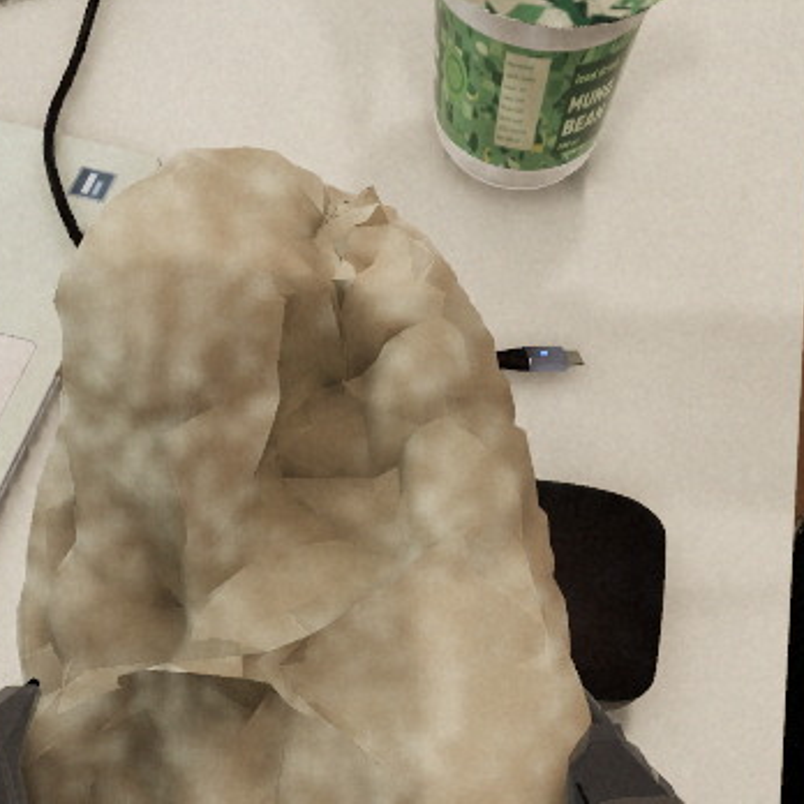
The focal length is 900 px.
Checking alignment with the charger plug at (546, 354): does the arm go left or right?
right
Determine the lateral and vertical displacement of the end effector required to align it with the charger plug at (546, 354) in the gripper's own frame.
right: 2.6 inches; down: 2.1 inches
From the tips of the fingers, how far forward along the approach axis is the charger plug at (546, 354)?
8.8 inches
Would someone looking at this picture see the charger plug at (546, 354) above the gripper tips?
yes
